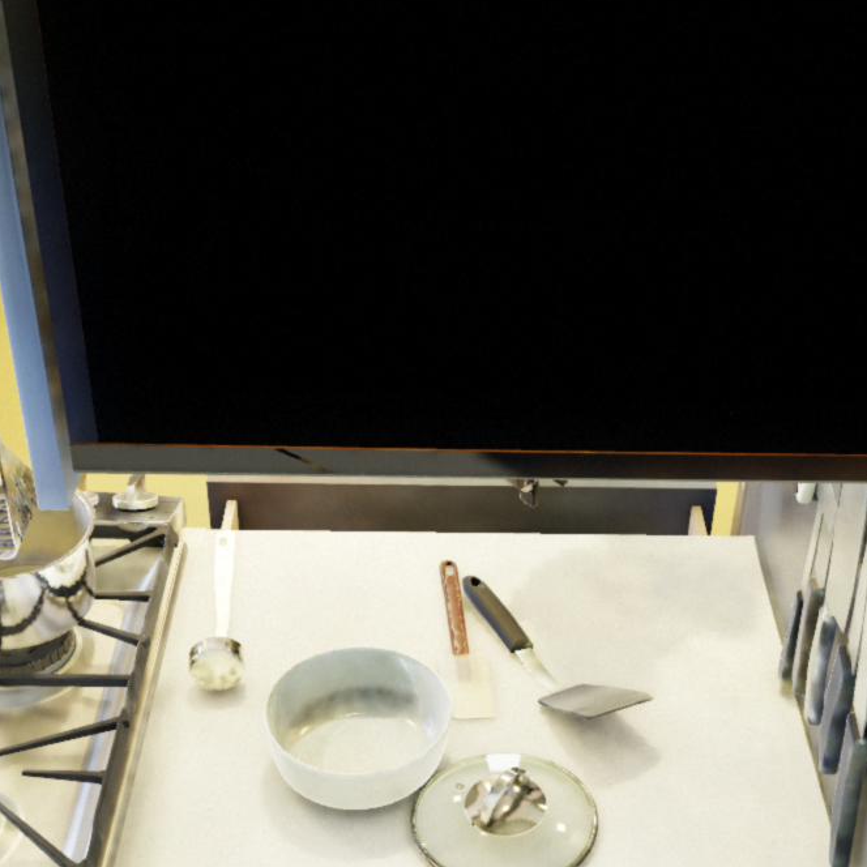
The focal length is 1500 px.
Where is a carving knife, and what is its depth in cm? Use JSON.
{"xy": [846, 671], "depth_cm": 131.1}
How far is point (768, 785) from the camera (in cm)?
145.5
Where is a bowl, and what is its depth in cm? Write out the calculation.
Position in the image: (372, 748)
Edge pixels: (265, 727), (450, 727)
Size in the image = 450 − 265 = 185 px
Real size ≈ 17.8 cm
Distance from the camera = focal length × real size / size in the image = 1500 × 17.8 / 185 = 144.3 cm
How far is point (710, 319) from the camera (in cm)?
87.5
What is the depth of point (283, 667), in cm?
156.1
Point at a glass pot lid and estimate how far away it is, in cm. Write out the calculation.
Position in the image: (462, 831)
Edge pixels: (410, 823), (598, 823)
Size in the image = 598 − 410 = 188 px
Real size ≈ 17.4 cm
Distance from the camera = focal length × real size / size in the image = 1500 × 17.4 / 188 = 138.8 cm
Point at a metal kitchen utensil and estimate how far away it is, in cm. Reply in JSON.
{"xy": [7, 457], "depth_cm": 104.7}
